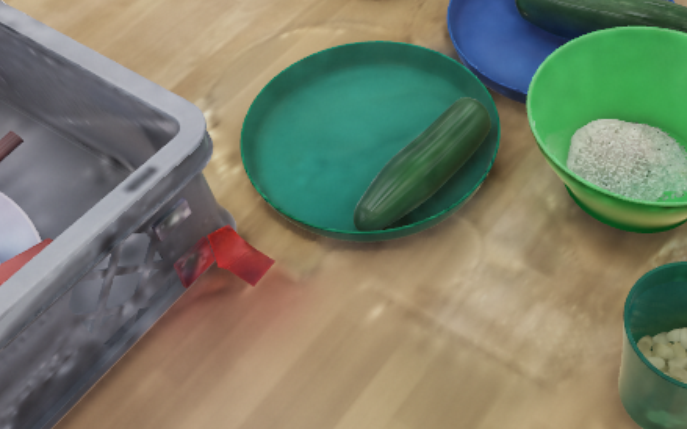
- spatial distance the dark green cup at (679, 293) to the green bowl at (607, 61): 7.9 inches
- deeper object, the green bowl at (607, 61) vs the surface at (2, 343): the green bowl at (607, 61)
- est. distance the surface at (91, 165) to the surface at (592, 27): 15.0 inches
- camera depth of the dark green cup at (679, 293): 18.4 inches
- direct distance the surface at (305, 209)–the surface at (2, 343): 8.6 inches
- the surface at (210, 218) vs the surface at (91, 165) nearer: the surface at (210, 218)
- the surface at (77, 133) depth (from camera): 25.5 inches
- the surface at (68, 132) observed depth: 26.0 inches
